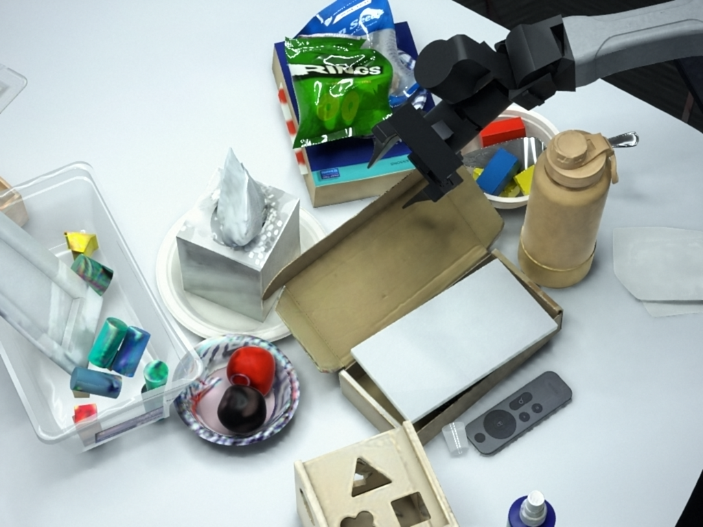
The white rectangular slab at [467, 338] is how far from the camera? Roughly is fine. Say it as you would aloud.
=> six feet
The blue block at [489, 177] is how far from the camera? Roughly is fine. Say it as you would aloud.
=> seven feet
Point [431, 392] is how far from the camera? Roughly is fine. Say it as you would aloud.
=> six feet
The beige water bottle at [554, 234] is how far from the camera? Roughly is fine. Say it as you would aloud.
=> six feet
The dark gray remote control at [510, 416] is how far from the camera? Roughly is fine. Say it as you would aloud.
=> six feet
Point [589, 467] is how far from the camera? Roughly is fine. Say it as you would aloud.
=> six feet
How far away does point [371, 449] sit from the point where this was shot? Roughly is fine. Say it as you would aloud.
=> six feet
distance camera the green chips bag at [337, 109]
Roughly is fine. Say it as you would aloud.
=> seven feet
